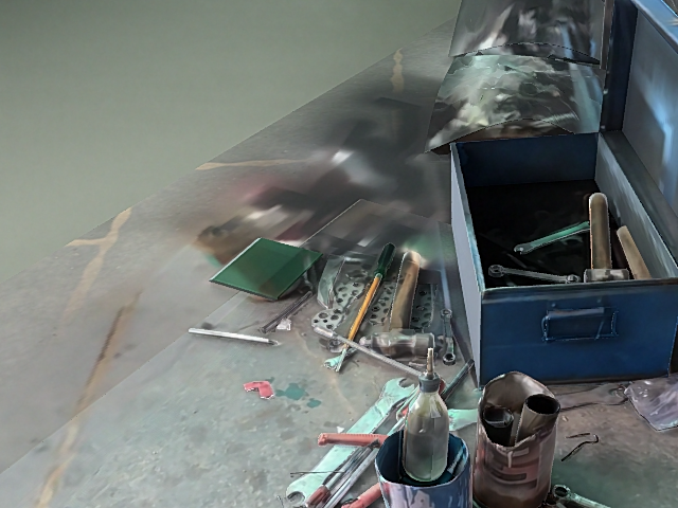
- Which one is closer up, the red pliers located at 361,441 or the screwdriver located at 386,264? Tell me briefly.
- The nearer one is the red pliers.
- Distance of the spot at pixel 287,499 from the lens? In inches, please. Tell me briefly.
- About 41.2 in.
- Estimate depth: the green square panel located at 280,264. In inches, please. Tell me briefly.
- 57.4 in.
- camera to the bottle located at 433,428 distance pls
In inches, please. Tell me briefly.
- 36.4 in.
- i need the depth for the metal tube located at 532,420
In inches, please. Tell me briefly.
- I'd estimate 36.8 in.
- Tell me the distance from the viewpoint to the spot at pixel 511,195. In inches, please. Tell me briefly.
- The spot at pixel 511,195 sits about 58.2 in away.
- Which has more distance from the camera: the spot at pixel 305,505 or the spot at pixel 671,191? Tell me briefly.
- The spot at pixel 671,191 is further.
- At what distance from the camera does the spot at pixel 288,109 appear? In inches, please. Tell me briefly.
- Estimated at 83.0 in.
